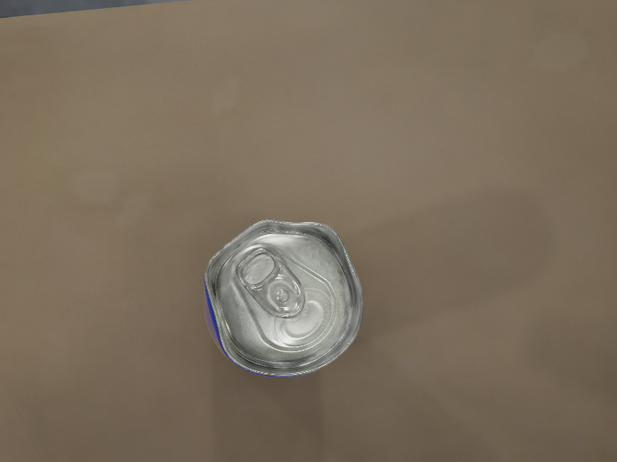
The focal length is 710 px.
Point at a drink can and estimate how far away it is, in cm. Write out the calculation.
Position in the image: (263, 304)
Edges: (203, 298), (362, 298)
Apparent size = 362 - 203 = 159 px
True size ≈ 5.1 cm
Depth = focal length · true size / apparent size = 710 · 5.1 / 159 = 22.8 cm
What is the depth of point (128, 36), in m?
0.38
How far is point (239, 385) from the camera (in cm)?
35.0
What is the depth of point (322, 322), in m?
0.23
